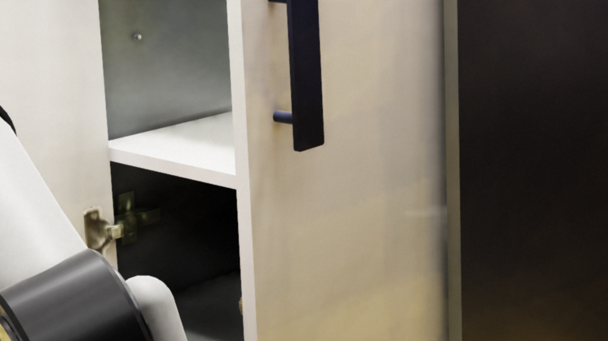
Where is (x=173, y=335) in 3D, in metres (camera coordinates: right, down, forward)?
(-0.073, 0.093, 0.957)

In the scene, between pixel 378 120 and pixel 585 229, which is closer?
pixel 378 120

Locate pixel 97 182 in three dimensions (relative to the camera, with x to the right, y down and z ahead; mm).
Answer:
(-226, 13, 1870)

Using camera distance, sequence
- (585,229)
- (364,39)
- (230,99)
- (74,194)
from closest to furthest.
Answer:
(364,39)
(585,229)
(74,194)
(230,99)

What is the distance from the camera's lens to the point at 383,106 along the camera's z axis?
4.744ft

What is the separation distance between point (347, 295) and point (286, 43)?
23.5 centimetres

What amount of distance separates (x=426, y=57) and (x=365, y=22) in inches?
3.57

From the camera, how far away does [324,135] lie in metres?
1.394

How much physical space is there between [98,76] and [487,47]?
1.704 ft

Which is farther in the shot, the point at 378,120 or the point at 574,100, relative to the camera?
the point at 574,100

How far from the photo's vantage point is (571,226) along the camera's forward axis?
1.635 meters

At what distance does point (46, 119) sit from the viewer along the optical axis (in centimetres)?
180.9

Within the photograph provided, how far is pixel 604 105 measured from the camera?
64.69 inches

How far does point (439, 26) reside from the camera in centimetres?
148.7

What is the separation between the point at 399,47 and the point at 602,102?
0.925ft

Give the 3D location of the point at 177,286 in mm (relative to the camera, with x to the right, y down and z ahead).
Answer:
(-150, 137, 2016)

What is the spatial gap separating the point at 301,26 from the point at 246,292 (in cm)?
22.1

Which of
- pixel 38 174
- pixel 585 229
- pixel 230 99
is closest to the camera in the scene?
pixel 38 174

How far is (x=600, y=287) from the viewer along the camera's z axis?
1.687 metres

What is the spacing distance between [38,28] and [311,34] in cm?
55.3

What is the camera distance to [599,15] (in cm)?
161.4

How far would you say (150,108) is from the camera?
76.54 inches

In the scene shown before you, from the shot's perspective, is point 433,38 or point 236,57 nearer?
point 236,57
